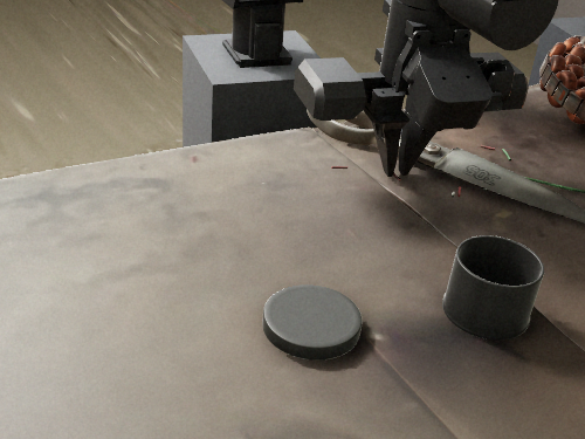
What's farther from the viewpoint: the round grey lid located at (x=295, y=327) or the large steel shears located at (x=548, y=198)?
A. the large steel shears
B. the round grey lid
A

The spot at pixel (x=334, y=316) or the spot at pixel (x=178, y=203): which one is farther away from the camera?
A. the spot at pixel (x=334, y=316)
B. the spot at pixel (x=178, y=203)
B

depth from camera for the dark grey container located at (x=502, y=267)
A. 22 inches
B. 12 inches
A

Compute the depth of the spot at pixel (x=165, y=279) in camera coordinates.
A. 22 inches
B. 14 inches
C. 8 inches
A

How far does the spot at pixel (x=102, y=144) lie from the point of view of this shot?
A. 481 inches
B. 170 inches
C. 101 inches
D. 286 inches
C

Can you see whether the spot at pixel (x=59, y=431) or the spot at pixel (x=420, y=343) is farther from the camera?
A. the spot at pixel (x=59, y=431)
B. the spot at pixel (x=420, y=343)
B

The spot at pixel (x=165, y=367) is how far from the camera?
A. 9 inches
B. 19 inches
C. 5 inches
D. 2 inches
B

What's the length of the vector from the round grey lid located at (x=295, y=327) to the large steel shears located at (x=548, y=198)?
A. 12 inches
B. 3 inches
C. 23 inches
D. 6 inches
A

